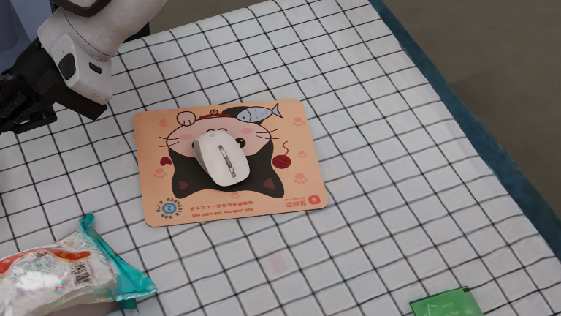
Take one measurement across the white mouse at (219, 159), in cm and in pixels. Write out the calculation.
Actual size ≈ 6.1 cm
Edges: (204, 169), (239, 146)
Size in the image = √((239 − 204)² + (169 − 146)²) = 42 px
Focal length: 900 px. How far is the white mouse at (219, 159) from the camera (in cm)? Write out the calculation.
Distance from the camera = focal length × actual size ÷ size in the image = 900 × 6.1 ÷ 42 = 130.7 cm
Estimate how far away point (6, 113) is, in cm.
114.7
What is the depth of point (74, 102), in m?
1.100
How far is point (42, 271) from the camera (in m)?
1.118
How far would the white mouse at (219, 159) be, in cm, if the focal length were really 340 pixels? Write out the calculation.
Distance from the camera = focal length × actual size ÷ size in the image = 340 × 6.1 ÷ 42 = 49.4 cm
